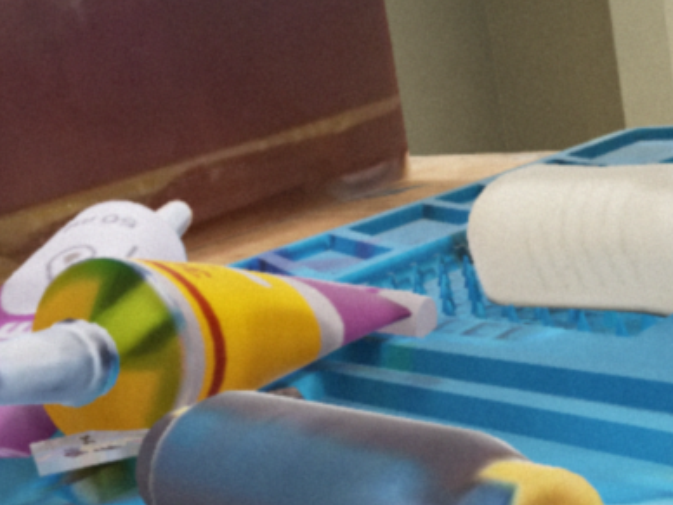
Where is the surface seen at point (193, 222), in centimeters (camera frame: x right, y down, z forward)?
(-4.4, -0.9, 37.9)

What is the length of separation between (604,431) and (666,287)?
53mm

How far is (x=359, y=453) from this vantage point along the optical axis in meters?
0.119

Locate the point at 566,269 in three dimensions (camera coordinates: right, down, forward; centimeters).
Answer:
(4.1, 0.3, 21.9)

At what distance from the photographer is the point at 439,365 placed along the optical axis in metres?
0.199

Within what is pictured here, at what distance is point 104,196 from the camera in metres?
0.358

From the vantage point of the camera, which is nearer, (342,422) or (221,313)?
(342,422)

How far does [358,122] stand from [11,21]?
0.133 metres

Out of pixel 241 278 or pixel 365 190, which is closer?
pixel 241 278

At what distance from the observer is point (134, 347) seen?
0.175 meters

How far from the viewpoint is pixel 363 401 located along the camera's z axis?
19.3 cm

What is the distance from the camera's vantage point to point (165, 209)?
28.6 centimetres

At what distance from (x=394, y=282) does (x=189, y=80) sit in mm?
135

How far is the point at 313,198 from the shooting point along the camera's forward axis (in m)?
0.413

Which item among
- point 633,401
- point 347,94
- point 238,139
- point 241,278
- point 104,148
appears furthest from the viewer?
point 347,94

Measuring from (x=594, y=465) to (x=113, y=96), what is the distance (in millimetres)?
237

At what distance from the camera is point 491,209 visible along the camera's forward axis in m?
0.230
